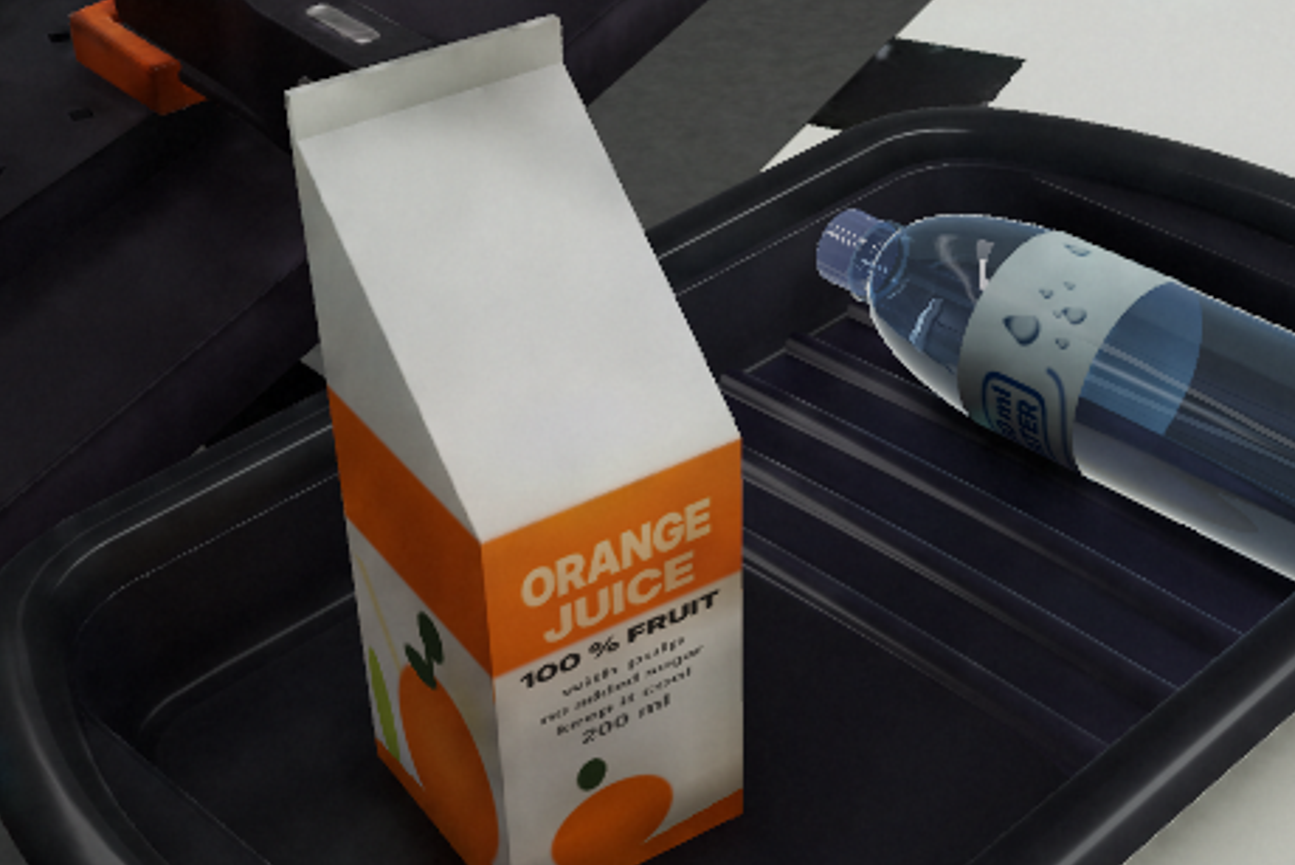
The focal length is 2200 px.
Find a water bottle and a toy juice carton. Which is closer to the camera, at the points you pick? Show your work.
Water bottle: pixel (1203, 381), depth: about 34.5 cm
Toy juice carton: pixel (510, 708), depth: about 27.5 cm
Compare the depths: 27.5 < 34.5
Closer to the camera: toy juice carton
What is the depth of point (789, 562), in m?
0.356
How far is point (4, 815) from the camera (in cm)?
28.1
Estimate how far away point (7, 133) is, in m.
0.421
